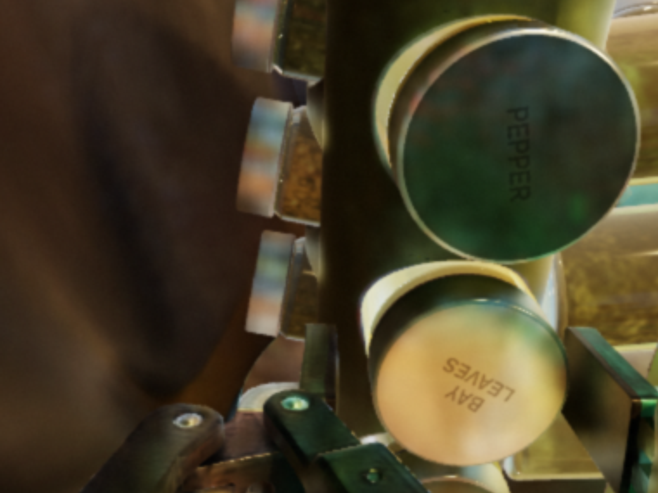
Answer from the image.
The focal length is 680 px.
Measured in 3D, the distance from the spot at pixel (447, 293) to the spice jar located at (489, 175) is 33 millimetres.
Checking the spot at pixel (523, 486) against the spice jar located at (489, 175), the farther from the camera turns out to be the spot at pixel (523, 486).
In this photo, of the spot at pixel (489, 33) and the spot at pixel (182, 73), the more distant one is the spot at pixel (182, 73).
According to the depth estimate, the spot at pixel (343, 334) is 192 millimetres from the camera.
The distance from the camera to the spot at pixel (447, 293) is 147 millimetres.
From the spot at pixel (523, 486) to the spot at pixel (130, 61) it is 236 millimetres.
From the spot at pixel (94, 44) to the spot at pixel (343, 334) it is 152 millimetres.
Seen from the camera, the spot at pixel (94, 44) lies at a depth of 256 millimetres.
